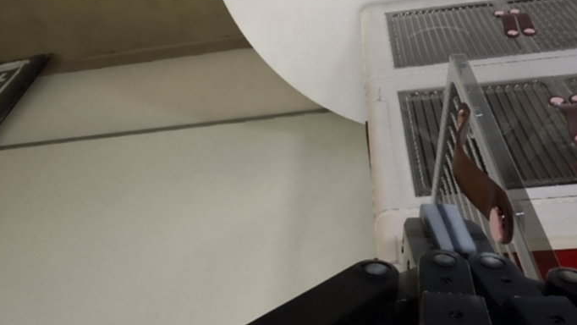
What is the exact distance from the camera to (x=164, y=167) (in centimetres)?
116.8

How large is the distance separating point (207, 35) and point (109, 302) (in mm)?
1107

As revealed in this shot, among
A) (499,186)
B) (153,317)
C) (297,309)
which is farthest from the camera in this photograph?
(153,317)

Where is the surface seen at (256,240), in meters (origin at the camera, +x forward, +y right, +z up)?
(0.916, -0.058, -0.148)

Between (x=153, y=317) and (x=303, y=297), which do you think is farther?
(x=153, y=317)

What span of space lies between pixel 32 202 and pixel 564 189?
1132 millimetres

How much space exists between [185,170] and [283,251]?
1.236 ft

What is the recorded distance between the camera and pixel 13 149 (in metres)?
1.39

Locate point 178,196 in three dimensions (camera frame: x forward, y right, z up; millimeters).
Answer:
(1070, -239, -74)

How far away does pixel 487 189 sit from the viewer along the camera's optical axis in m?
0.20

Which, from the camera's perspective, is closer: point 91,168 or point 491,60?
point 491,60

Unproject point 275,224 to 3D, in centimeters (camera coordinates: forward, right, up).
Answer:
(93.8, -2.4, -12.1)

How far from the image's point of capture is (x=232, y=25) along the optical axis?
66.86 inches

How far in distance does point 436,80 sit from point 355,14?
0.32 metres

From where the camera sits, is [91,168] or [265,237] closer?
[265,237]

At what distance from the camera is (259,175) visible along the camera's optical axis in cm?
106.6

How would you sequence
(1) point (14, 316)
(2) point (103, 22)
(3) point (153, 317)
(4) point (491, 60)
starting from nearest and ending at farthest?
(4) point (491, 60), (3) point (153, 317), (1) point (14, 316), (2) point (103, 22)

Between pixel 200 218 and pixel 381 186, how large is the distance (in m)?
0.59

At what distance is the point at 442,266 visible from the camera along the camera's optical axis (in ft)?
0.38

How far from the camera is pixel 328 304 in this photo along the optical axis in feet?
0.34

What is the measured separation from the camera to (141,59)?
1.73m

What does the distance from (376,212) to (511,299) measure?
37.6 centimetres

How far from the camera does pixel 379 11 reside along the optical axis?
0.83m
